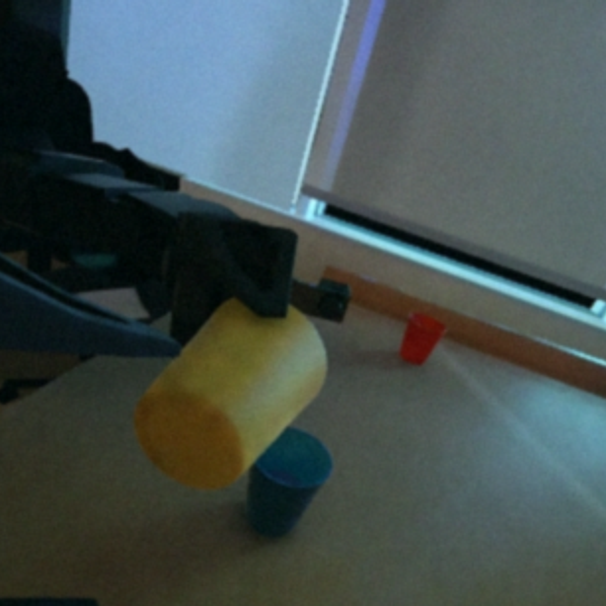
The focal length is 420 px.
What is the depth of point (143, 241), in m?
0.351
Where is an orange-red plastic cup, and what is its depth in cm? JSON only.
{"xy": [427, 340], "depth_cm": 78.8}
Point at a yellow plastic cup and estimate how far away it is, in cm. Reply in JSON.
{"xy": [220, 431], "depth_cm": 16.6}
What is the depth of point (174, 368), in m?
0.178
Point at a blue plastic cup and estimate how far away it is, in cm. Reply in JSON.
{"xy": [283, 466], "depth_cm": 42.8}
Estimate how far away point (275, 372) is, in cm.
19.1
